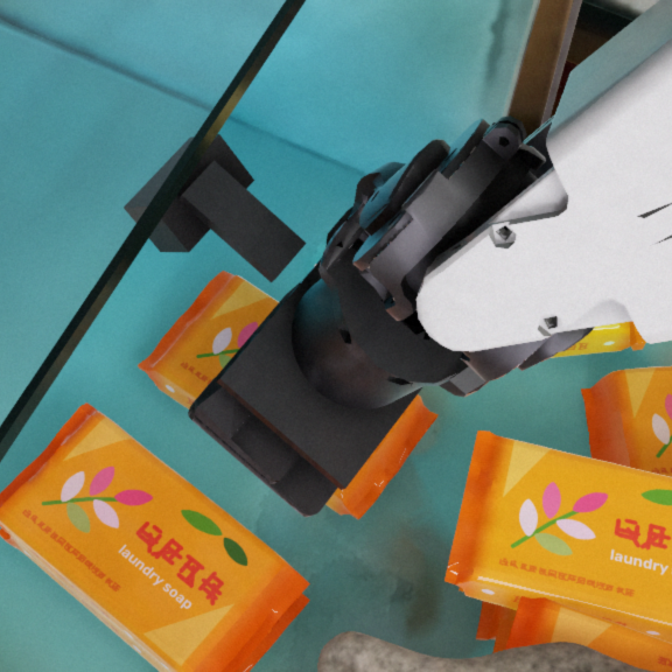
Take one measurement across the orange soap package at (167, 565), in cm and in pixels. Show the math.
Real span ≈ 12.7 cm
Endpoints: (38, 457), (260, 643)
Span in pixels = √((260 − 38)² + (643 − 457)²) = 290 px
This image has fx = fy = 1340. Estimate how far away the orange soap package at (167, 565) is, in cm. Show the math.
Distance = focal length × real span ÷ span in pixels = 1340 × 12.7 ÷ 290 = 58.7 cm
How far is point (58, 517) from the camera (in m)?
0.560
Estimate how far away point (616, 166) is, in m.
0.362
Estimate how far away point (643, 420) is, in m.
0.621
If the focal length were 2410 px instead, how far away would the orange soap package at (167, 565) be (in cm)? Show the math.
Distance = focal length × real span ÷ span in pixels = 2410 × 12.7 ÷ 290 = 105.5 cm
